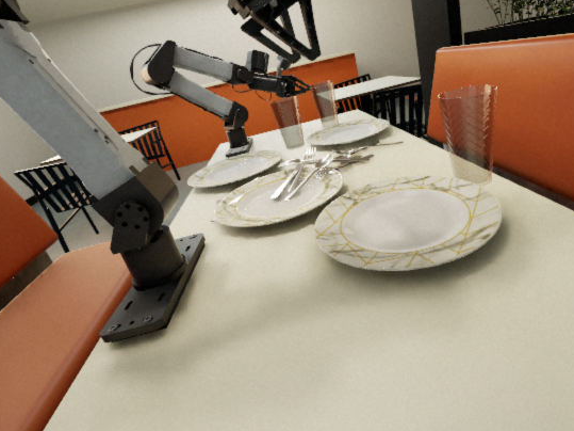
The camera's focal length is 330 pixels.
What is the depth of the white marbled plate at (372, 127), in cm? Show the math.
Actual size ≈ 25.3 cm
Edge pixels: (306, 142), (388, 122)
Apparent size = √((388 − 306)² + (142 − 122)²) = 84 px
Distance from the camera = focal length × actual size ÷ apparent size = 330 × 25.3 ÷ 84 = 99.4 cm
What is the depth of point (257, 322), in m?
0.35
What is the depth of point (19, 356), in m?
0.86
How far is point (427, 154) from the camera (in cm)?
71.7
